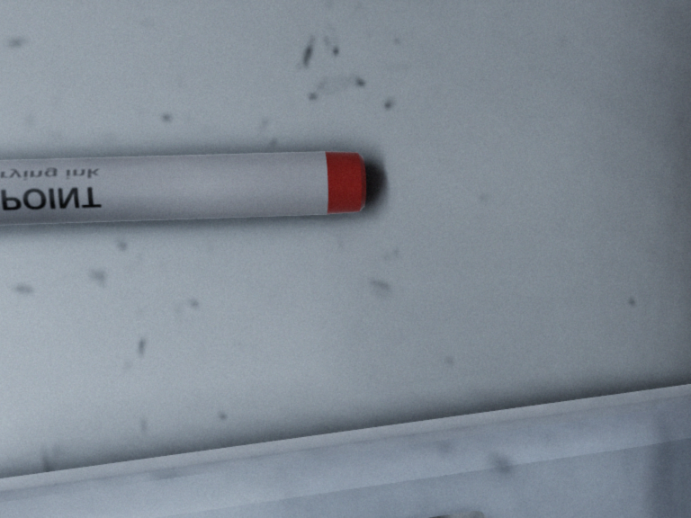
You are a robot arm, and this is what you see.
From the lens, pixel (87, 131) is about 15.0 cm away.
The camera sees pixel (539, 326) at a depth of 15.2 cm.
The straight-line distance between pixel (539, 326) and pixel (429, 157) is 3.2 cm.
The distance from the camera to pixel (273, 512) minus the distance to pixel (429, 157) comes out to -3.1 cm.
